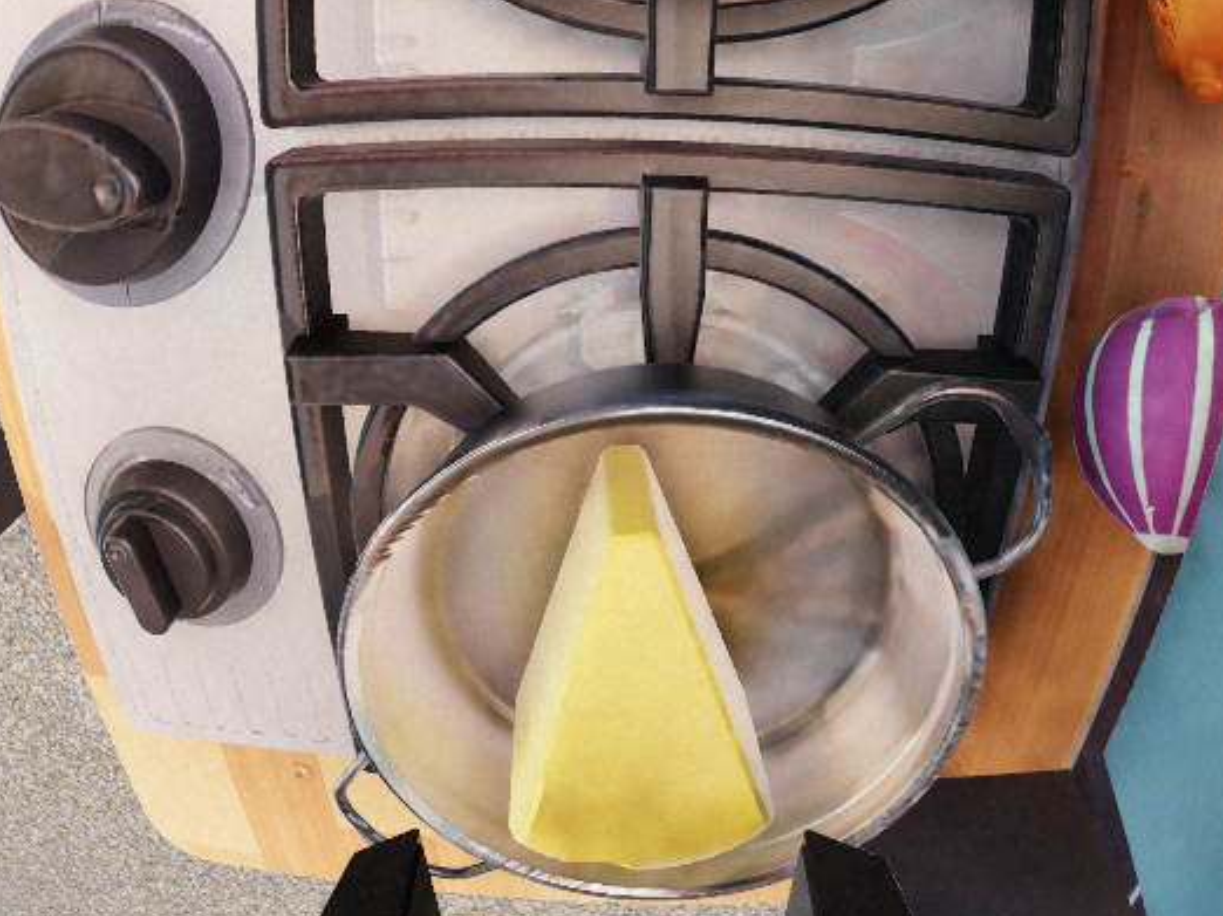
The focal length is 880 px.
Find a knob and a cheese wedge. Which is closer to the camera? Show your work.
Knob: pixel (165, 558), depth ~ 15.8 cm
Cheese wedge: pixel (603, 682), depth ~ 11.4 cm
Depths: 11.4 < 15.8
Closer to the camera: cheese wedge
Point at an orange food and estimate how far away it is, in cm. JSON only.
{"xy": [1219, 8], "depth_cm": 10.6}
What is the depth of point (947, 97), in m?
0.13
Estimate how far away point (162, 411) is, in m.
0.16
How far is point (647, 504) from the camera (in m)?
0.12
